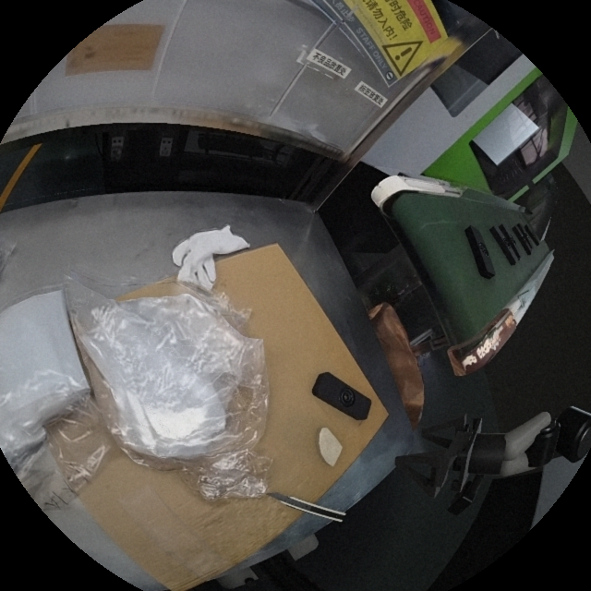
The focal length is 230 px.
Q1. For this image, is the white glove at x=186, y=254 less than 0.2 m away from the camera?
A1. Nope.

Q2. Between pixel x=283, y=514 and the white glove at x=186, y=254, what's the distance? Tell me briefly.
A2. About 0.457 m apart.

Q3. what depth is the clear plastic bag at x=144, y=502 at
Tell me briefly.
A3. Estimated at 0.154 m.

